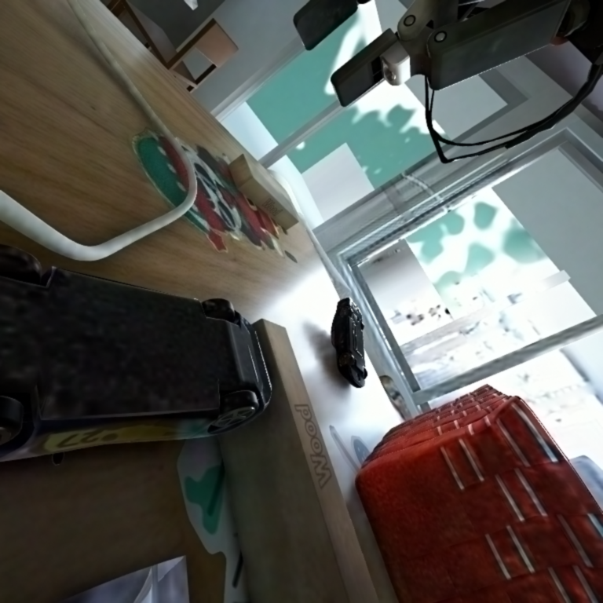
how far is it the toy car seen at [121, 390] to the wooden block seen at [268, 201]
22 cm
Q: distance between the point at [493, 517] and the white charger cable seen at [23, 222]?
17 cm
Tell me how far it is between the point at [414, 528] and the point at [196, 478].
11 cm
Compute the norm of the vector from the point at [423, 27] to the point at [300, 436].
20 cm
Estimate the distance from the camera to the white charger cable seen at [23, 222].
5 cm
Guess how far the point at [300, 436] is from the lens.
8 cm
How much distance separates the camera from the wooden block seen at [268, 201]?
25 cm
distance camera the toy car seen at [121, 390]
5 cm
